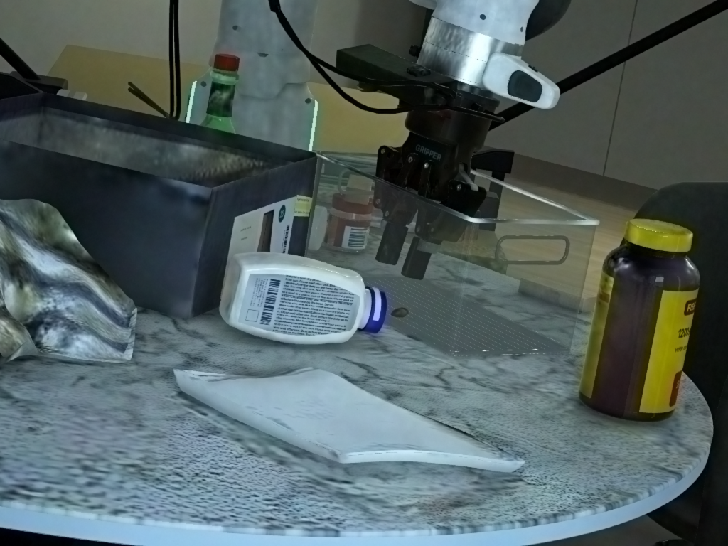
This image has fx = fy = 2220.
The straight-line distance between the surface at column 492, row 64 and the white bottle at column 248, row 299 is 0.31 m.
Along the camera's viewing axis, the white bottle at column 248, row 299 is 1.85 m out.
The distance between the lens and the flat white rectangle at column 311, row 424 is 1.62 m.
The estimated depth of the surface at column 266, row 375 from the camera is 1.75 m.
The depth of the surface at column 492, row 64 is 1.95 m.
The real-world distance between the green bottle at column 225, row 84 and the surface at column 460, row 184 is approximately 0.36 m.
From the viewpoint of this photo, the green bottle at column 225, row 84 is 2.21 m away.
